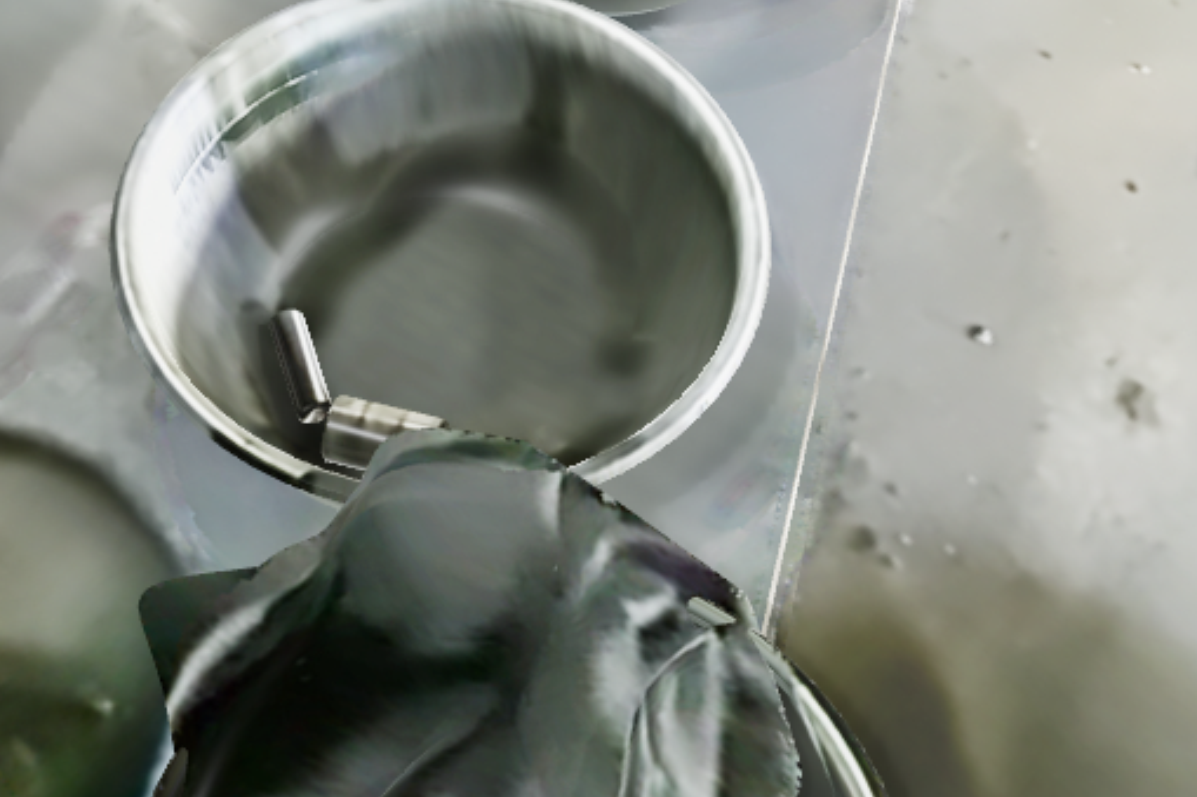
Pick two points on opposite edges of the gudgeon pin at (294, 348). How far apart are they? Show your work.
True size ≈ 4.4 cm
Opposite edges: (282, 310), (317, 420)
Size in the image = √((317 − 282)² + (420 − 310)²) = 115 px
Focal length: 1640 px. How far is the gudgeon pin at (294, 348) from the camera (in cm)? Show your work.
Depth = focal length × true size ÷ size in the image = 1640 × 4.4 ÷ 115 = 62.7 cm
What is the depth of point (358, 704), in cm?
44.8
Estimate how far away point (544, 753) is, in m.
0.453
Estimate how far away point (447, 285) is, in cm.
62.7
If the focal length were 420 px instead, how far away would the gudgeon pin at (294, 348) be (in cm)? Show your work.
Depth = focal length × true size ÷ size in the image = 420 × 4.4 ÷ 115 = 16.1 cm
